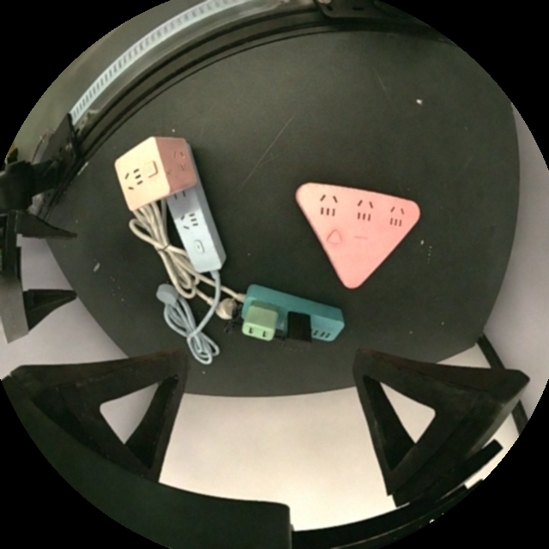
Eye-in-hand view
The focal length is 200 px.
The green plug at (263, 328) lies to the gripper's left.
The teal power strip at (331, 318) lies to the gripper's right.
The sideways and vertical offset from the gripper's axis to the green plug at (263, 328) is 1.1 centimeters left and 5.5 centimeters down.
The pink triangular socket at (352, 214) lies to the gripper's right.
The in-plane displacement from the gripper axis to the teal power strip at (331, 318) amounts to 8.8 centimeters right and 6.4 centimeters down.
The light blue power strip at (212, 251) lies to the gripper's left.
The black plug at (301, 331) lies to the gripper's right.
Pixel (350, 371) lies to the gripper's right.
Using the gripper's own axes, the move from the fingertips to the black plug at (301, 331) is 3.8 centimeters right, 6.6 centimeters down and 15.9 centimeters forward.
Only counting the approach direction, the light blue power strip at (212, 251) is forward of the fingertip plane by 17.2 centimeters.
